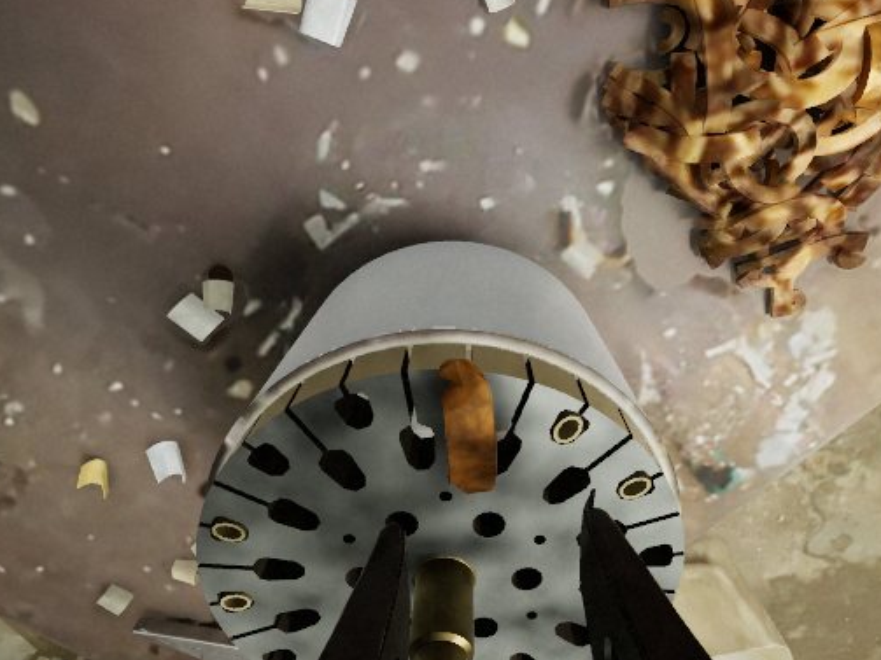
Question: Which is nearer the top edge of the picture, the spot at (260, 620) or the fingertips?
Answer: The fingertips are closer to the top edge than the spot at (260, 620).

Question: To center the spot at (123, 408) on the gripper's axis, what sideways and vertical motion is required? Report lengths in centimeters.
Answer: Aligning the claw with the spot at (123, 408) in the gripper's own frame takes 15.6 centimeters to the left and 6.7 centimeters down.

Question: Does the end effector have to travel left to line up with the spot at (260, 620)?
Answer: Yes.

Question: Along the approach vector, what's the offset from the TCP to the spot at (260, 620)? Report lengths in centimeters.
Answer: The spot at (260, 620): 1.4 centimeters.

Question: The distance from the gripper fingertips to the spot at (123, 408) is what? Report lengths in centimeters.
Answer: The fingertips are 20.2 centimeters from the spot at (123, 408).

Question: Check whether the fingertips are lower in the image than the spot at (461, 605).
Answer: No.

